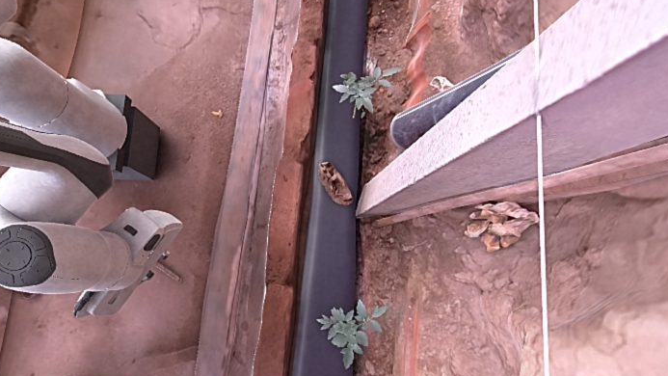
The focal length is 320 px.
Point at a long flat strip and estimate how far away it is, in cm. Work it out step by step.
Pixel: (257, 67)
Edge pixels: (217, 217), (250, 222)
Apparent size = sqrt((250 - 217)^2 + (222 - 217)^2) = 33 px
True size: about 7.8 cm
Depth = focal length * true size / apparent size = 320 * 7.8 / 33 = 75.6 cm
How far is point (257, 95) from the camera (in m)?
0.815
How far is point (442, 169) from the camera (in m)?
0.344
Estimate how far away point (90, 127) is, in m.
0.614
